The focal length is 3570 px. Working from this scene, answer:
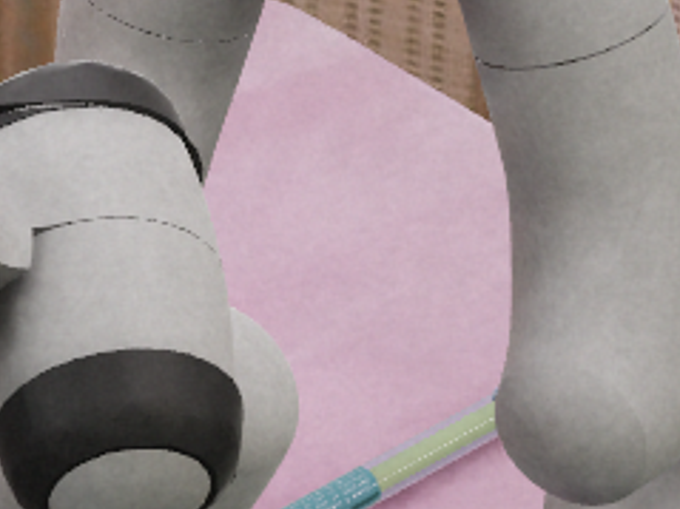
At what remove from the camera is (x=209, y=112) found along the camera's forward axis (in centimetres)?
197.4

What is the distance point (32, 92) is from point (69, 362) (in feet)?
0.457

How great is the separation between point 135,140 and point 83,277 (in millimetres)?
79

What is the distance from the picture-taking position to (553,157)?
1925 mm

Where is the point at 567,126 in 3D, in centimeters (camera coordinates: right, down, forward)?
(12.2, -6.8, 191.4)

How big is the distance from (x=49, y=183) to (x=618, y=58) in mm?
502

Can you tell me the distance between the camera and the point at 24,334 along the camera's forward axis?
145.8 centimetres

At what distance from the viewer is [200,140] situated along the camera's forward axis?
197.1cm

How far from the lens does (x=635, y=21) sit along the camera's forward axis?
1.902 m

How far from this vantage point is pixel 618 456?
1.921 metres

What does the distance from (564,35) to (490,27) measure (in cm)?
4.2

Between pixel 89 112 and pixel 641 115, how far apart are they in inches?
19.05

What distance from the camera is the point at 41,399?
143.9 cm

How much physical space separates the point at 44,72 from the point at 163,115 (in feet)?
0.178

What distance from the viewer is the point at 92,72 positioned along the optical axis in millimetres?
1530

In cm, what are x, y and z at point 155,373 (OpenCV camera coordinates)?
(-7.4, 4.8, 143.7)

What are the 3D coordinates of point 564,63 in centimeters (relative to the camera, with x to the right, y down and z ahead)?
(11.9, -10.1, 189.9)

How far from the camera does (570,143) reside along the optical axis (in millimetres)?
1918
